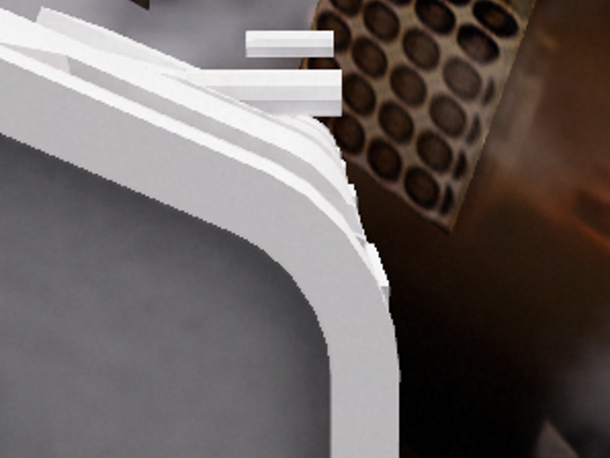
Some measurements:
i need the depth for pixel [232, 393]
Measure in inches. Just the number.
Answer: 2.5
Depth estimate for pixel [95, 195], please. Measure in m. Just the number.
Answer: 0.062
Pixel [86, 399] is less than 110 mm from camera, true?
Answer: Yep
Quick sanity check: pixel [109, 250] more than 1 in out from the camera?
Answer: Yep
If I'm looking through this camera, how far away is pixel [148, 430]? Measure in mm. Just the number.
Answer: 63
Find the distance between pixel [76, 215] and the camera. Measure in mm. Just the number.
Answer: 62
